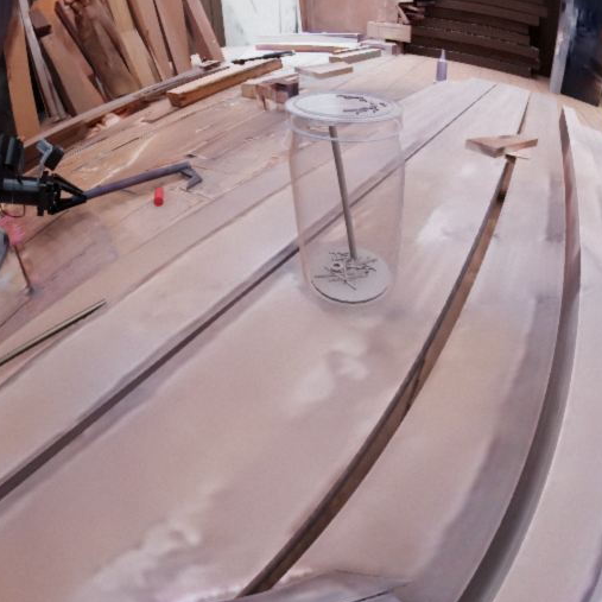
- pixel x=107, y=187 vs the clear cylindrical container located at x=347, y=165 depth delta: 15.6 in
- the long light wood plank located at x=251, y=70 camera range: 51.3 in
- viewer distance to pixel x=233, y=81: 48.8 in
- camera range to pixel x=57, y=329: 10.1 in
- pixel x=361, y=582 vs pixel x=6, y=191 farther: pixel x=6, y=191
